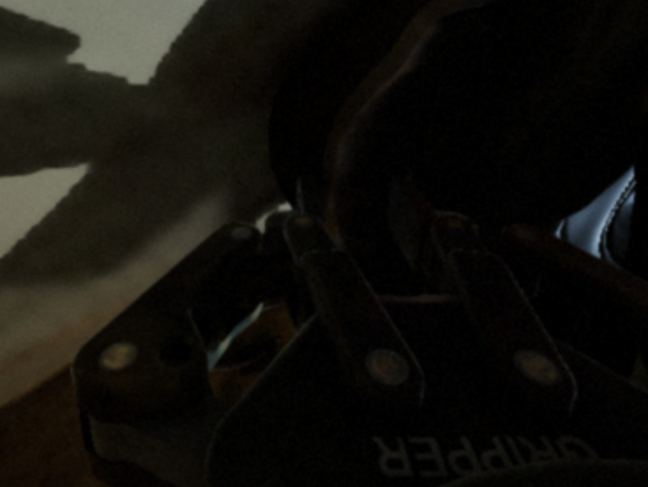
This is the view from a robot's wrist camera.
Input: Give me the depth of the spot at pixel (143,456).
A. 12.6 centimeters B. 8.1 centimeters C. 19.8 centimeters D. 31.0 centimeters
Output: B
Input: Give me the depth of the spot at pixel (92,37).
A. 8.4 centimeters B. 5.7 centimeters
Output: A
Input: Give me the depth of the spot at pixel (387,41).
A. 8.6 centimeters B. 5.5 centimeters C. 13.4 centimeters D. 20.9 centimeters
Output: C
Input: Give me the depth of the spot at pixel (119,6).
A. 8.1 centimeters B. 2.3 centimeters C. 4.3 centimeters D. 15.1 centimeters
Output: A
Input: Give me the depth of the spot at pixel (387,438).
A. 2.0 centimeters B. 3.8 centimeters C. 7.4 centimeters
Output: C
